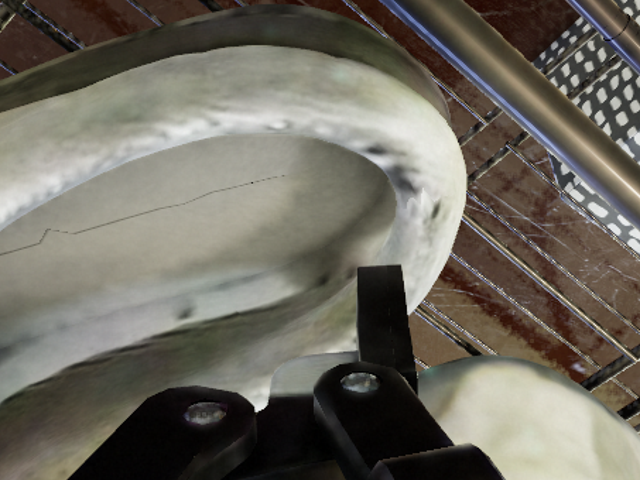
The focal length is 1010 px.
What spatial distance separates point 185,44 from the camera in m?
0.207

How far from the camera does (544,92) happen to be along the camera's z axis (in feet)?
0.755

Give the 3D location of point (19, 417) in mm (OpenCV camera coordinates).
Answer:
(-72, 42, 249)

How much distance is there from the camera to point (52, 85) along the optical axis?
0.213 meters

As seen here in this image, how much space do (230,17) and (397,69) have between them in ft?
0.122

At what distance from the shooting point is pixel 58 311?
0.843 ft

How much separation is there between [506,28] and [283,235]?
1.180ft

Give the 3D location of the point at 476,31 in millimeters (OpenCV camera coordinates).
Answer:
(35, -46, 220)

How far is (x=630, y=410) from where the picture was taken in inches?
11.77

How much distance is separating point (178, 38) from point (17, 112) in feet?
0.117

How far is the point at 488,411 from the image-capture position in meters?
0.271

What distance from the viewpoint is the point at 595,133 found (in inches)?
9.38

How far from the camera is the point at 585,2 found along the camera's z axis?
397 mm

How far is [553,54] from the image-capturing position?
1.830ft

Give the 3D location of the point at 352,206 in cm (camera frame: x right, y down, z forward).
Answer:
(0.8, -0.8, 23.6)
